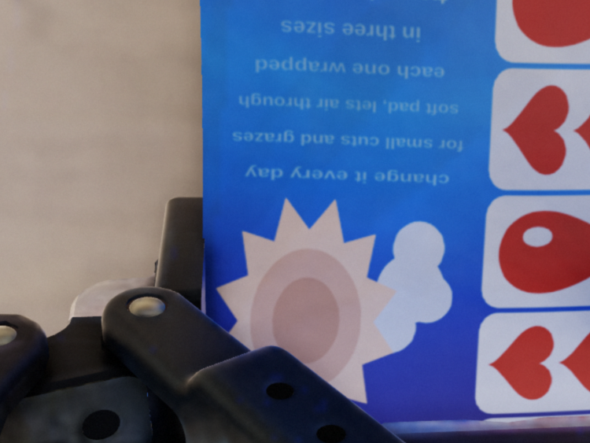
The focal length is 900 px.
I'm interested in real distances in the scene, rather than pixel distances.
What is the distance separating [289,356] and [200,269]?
3.5 centimetres

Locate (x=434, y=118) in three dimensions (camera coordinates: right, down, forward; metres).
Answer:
(0.022, -0.016, 0.143)

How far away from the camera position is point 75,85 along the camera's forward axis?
19.4 centimetres

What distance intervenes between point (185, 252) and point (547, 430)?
0.203 ft

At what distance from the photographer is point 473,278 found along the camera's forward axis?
14.8 centimetres

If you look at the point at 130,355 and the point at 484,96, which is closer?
the point at 130,355

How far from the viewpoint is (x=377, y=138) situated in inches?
5.61

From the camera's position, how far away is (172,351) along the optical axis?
10.9 centimetres

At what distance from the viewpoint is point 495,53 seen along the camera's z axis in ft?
0.465

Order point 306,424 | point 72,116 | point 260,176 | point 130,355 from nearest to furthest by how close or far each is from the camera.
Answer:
1. point 306,424
2. point 130,355
3. point 260,176
4. point 72,116

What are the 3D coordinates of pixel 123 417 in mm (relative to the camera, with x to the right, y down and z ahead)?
(-23, 26, 118)

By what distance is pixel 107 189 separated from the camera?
0.644 ft

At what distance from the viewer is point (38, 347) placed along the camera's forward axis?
0.112m

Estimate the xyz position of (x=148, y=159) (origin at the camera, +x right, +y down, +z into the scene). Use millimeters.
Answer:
(-32, -13, 196)

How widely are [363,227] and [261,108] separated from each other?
0.98 inches

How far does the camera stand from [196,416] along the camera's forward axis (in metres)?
0.101

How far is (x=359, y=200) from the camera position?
14.4 centimetres

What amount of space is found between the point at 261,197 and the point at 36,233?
0.243ft

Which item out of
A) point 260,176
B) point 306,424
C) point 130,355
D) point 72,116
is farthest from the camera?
point 72,116

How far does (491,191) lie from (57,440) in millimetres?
77

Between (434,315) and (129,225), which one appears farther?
(129,225)

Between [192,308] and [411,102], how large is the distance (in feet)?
0.163

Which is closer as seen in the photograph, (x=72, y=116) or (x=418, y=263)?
(x=418, y=263)
